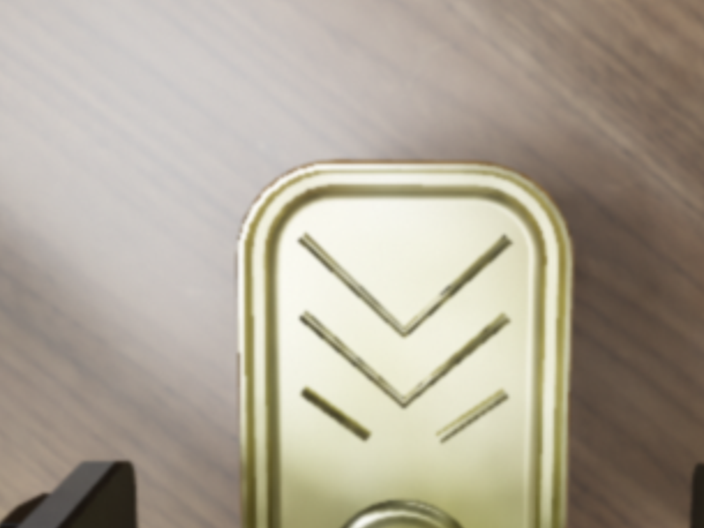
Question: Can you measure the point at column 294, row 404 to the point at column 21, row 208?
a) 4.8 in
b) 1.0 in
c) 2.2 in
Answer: a

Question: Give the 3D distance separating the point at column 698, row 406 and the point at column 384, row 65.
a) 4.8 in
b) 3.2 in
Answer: a

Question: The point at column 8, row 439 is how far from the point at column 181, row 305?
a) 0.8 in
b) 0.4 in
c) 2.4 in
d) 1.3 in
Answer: c

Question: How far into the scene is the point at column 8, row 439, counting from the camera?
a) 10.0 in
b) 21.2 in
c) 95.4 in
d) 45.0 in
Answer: a

